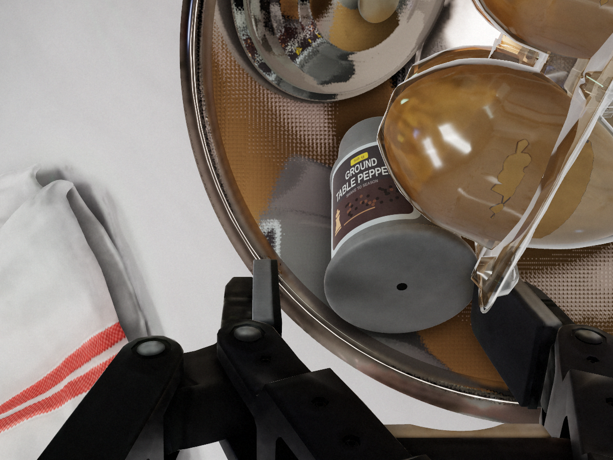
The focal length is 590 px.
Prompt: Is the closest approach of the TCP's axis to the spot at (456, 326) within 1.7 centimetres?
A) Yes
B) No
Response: B

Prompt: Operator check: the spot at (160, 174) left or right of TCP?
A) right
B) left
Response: B

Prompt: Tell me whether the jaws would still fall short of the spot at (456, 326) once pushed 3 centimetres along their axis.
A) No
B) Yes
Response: A

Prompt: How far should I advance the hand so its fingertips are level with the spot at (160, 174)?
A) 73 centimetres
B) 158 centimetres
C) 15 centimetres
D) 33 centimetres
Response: C

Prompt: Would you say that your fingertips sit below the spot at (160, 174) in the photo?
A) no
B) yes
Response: B

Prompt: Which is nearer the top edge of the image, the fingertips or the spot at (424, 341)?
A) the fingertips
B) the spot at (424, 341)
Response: A

